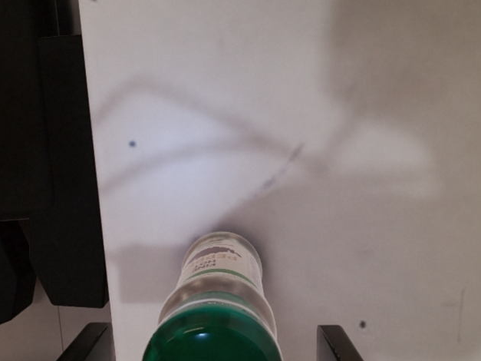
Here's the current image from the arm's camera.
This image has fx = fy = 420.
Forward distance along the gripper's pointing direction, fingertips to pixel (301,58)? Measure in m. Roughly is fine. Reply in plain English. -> In the pointing direction, the distance still to close between the jaws and pixel (301,58) is 0.07 metres.
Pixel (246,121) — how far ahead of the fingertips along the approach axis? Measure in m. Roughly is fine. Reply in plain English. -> The axial distance from the jaws to pixel (246,121) is 0.07 metres.
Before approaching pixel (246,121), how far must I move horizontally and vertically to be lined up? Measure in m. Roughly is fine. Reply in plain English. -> The lateral and vertical move bringing the gripper in line with pixel (246,121) is 0.01 metres right and 0.08 metres up.
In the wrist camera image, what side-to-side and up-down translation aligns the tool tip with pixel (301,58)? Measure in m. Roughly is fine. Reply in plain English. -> Aligning the claw with pixel (301,58) in the gripper frame takes 0.04 metres right and 0.11 metres up.
